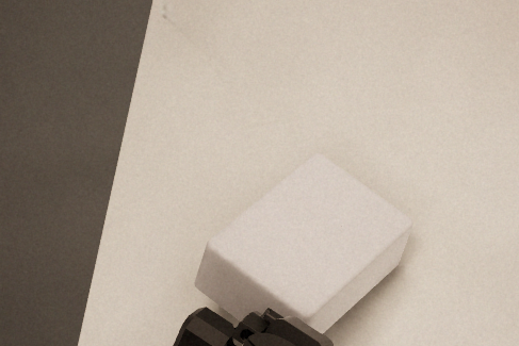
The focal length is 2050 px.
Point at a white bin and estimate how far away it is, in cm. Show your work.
Pixel: (304, 234)
Edges: (255, 201), (352, 306)
Span in the image = √((352 - 255)² + (306 - 201)²) = 143 px
Physical span ≈ 11.6 cm
Distance from the camera = focal length × physical span / span in the image = 2050 × 11.6 / 143 = 166.3 cm
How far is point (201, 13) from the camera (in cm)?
183.8
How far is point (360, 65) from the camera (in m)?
1.818
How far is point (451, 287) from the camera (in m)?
1.721
